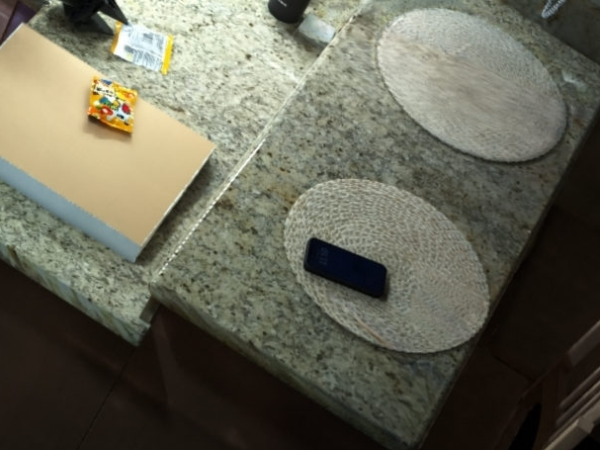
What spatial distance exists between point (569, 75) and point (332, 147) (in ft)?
2.117

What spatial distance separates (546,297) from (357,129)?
0.621 m

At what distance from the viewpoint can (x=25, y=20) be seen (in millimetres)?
4178

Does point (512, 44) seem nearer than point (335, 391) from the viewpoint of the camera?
No

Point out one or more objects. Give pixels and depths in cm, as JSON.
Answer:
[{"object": "bottle", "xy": [289, 5], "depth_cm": 429.4}, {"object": "black phone", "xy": [351, 265], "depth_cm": 376.1}, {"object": "woven placemat", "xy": [456, 297], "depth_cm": 383.2}]

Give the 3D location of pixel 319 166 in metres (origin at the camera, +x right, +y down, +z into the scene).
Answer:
(0.034, -0.101, 3.917)

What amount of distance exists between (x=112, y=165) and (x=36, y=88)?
0.646 feet

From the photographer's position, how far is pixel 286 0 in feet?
14.073

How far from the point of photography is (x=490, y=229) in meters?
3.988

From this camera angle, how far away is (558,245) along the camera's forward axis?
4.522m

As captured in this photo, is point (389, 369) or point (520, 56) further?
point (520, 56)

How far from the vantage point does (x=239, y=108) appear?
411.4cm

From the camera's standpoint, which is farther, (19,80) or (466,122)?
(466,122)

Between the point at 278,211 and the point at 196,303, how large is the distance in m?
0.291

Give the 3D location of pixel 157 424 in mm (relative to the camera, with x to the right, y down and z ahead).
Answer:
(-240, 337, 3805)

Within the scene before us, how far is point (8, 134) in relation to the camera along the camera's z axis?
12.400 ft

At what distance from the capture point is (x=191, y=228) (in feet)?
12.129

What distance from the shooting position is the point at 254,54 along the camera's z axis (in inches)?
166.52
